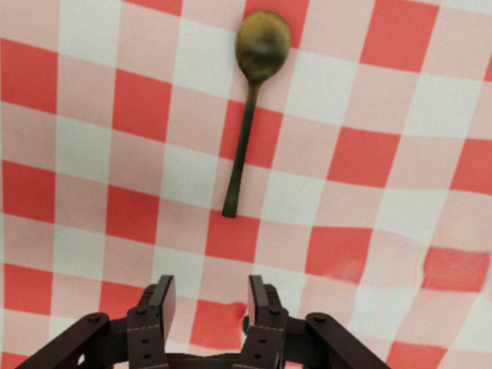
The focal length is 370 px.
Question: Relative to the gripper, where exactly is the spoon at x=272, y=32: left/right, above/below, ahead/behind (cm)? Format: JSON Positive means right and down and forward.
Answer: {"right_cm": 3.8, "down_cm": -14.4, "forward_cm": 8.0}

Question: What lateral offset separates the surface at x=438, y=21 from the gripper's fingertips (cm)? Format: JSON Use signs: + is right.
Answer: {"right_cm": 14.5}

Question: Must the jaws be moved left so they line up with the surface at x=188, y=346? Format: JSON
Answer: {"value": true}

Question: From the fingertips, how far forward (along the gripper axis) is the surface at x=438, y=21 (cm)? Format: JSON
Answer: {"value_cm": 8.4}

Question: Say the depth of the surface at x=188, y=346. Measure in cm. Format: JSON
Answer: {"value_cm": 31.0}

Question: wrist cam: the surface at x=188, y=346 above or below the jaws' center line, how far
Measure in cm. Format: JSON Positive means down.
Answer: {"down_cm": 9.2}

